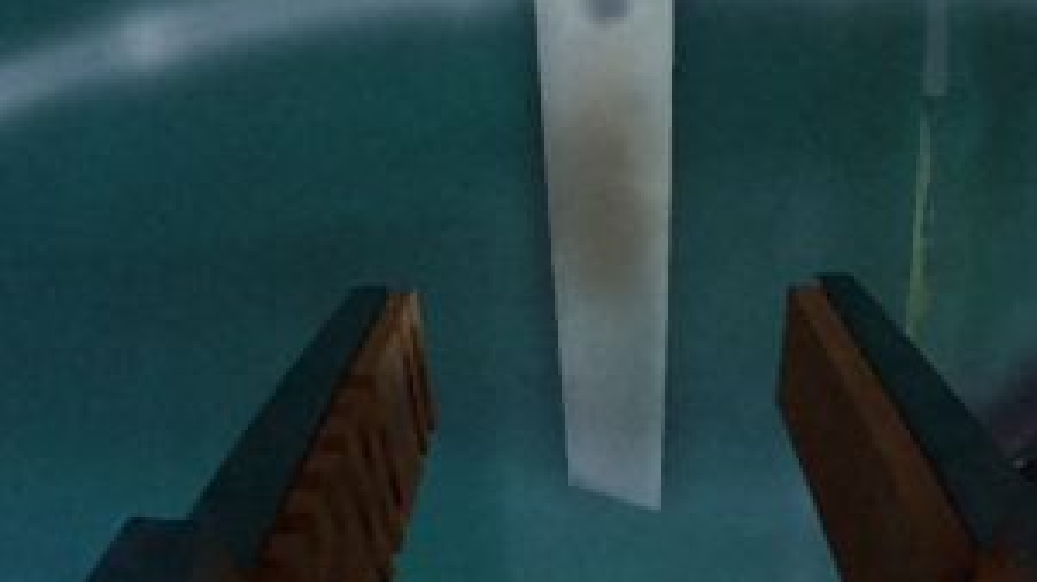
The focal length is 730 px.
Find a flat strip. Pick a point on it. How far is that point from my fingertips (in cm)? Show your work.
Where the fingertips would meet: pixel (604, 348), depth ≈ 7.4 cm
Flat strip: pixel (618, 428), depth ≈ 12.2 cm
Forward = object depth - fingertip depth = 12.2 - 7.4 = 4.8 cm
Right of the fingertips ≈ 0.2 cm
Down from the fingertips ≈ 1.4 cm
Total distance = √(forward² + right² + down²) = √(4.8² + 0.2² + 1.4²) = 5.0 cm
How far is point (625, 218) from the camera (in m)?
0.103
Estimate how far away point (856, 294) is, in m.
0.067
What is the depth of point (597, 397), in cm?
11.9
